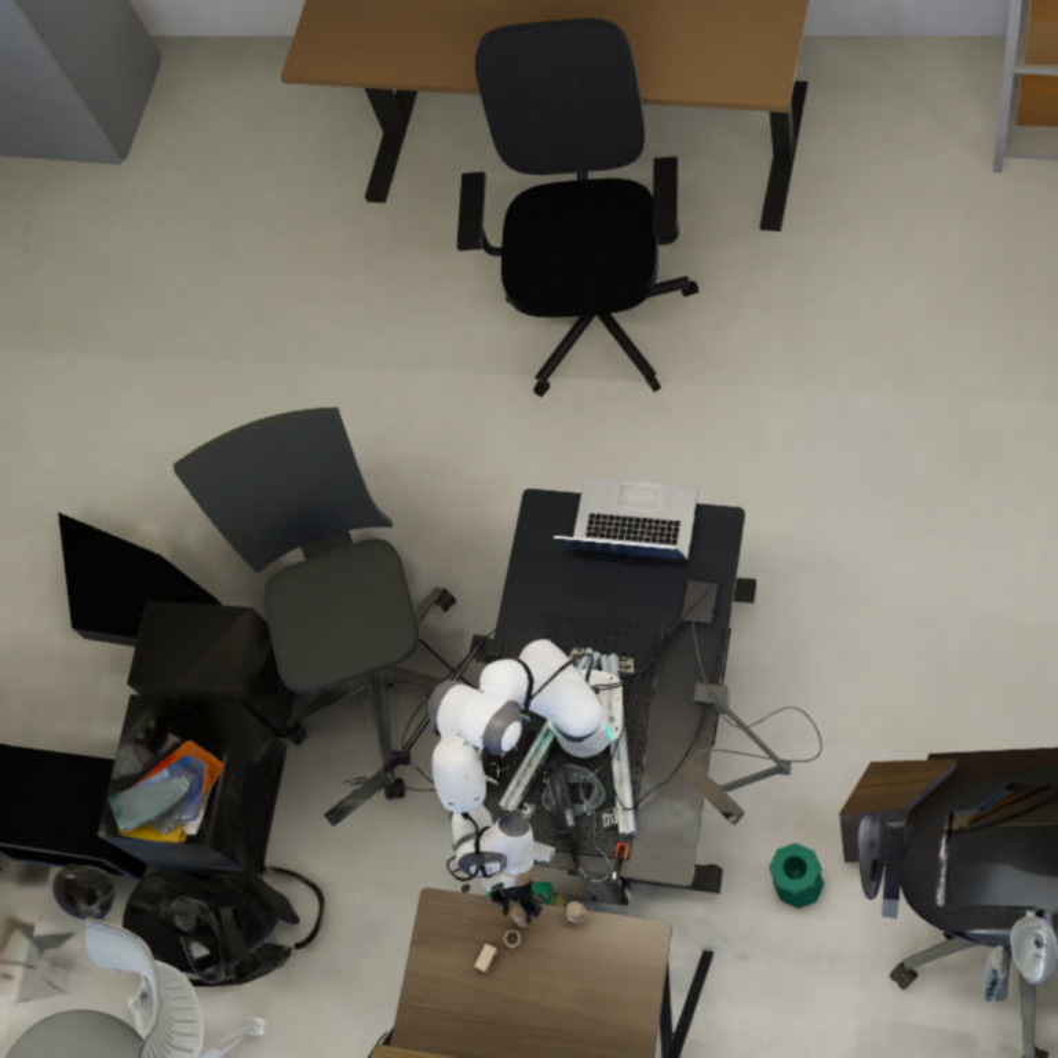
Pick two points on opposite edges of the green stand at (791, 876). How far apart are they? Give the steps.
Actual size ≈ 13.4 cm
Edge pixels: (773, 884), (820, 866)
Size in the image = sqrt((820 - 773)^2 + (884 - 866)^2) = 50 px
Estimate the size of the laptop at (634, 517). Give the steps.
Actual size ≈ 30.9 cm
Edge pixels: (577, 513), (692, 523)
Size in the image = sqrt((692 - 577)^2 + (523 - 513)^2) = 115 px
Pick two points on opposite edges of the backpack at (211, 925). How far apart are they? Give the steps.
Actual size ≈ 33.2 cm
Edge pixels: (211, 869), (211, 986)
Size in the image = 986 - 869 = 117 px
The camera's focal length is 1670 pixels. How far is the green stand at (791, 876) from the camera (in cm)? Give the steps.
Distance from the camera = focal length * actual size / size in the image = 1670 * 13.4 / 50 = 447.6 cm
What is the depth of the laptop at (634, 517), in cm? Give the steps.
Distance from the camera = focal length * actual size / size in the image = 1670 * 30.9 / 115 = 448.7 cm
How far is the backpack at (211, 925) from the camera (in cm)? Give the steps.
Distance from the camera = focal length * actual size / size in the image = 1670 * 33.2 / 117 = 473.9 cm
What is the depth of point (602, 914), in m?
4.035
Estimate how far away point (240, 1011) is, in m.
4.824
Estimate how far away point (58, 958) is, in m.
4.998
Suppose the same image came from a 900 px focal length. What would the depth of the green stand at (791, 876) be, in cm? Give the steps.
Distance from the camera = focal length * actual size / size in the image = 900 * 13.4 / 50 = 241.2 cm
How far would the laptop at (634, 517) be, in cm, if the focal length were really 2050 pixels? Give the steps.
Distance from the camera = focal length * actual size / size in the image = 2050 * 30.9 / 115 = 550.8 cm
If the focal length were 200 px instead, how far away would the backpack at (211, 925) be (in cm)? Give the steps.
Distance from the camera = focal length * actual size / size in the image = 200 * 33.2 / 117 = 56.8 cm
